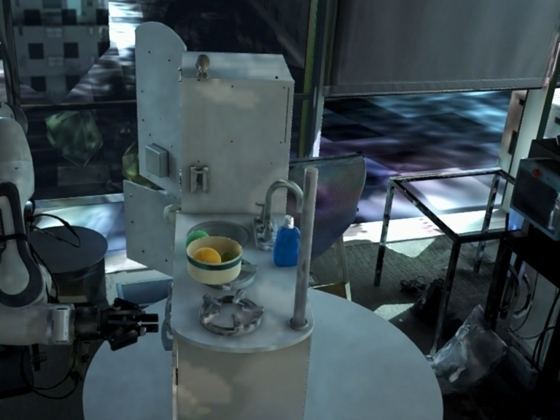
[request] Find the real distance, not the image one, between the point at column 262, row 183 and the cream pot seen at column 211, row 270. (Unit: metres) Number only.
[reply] 0.43
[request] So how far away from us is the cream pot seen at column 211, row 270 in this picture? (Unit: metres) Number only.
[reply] 1.53
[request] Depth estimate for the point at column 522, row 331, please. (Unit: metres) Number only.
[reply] 3.02
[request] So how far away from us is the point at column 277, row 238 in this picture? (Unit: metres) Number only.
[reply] 1.67
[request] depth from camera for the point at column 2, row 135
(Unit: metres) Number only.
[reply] 1.51
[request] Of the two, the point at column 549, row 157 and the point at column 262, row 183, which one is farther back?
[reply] point at column 549, row 157
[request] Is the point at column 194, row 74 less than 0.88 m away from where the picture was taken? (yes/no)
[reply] no
